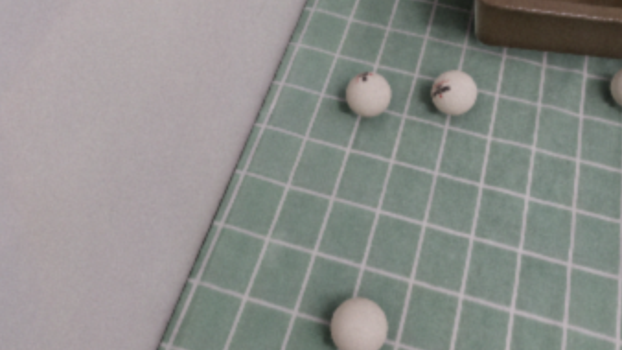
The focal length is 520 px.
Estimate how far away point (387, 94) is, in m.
0.456
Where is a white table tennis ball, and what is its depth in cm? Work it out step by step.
Pixel: (361, 338)
Edges: (331, 326), (387, 326)
Size in pixels = 387 - 331 = 56 px
Physical size ≈ 3.9 cm
Distance from the camera = focal length × physical size / size in pixels = 520 × 3.9 / 56 = 36.2 cm
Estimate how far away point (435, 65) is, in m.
0.510
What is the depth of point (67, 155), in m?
0.229
